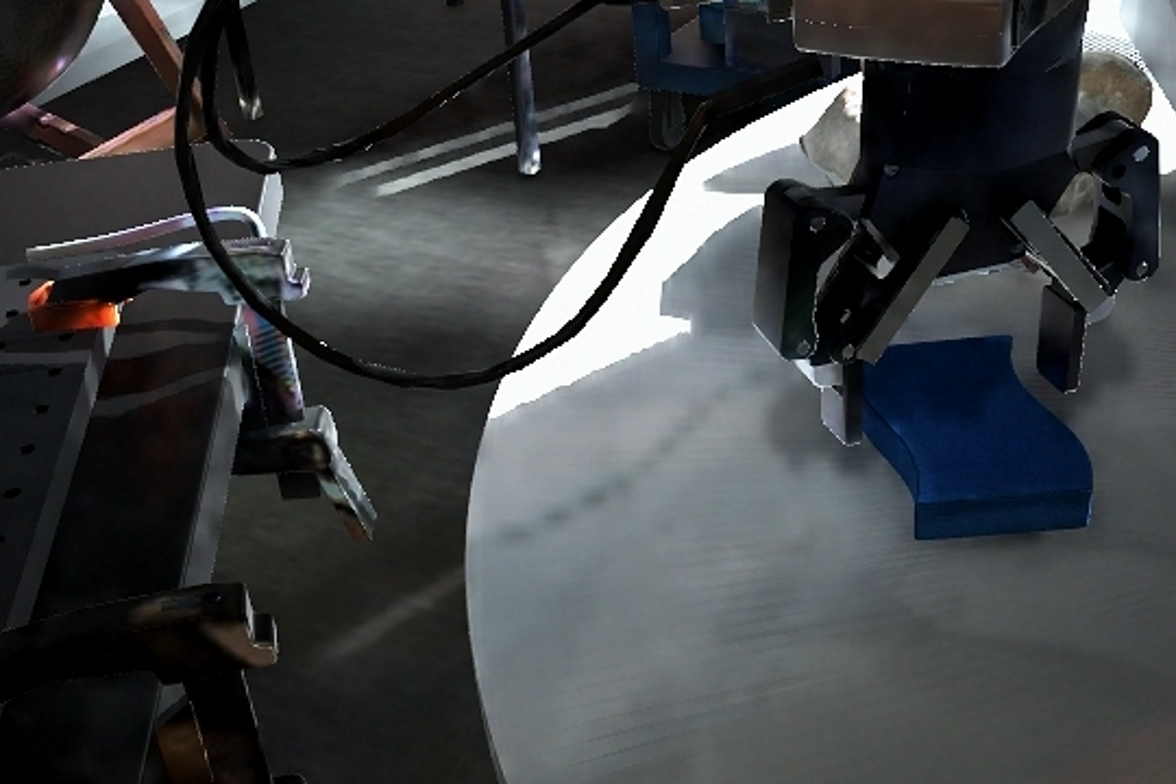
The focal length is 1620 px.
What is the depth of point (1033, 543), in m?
0.58
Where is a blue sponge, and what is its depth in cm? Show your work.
Position in the image: (1005, 469)
Endpoints: (873, 444), (1070, 429)
Size in pixels = sqrt((1070 - 873)^2 + (444 - 429)^2) = 198 px
Actual size: about 7.4 cm
Depth = focal length * actual size / size in pixels = 1620 * 7.4 / 198 = 60.5 cm
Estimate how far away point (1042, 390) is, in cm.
66.1
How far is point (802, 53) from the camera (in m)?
2.44
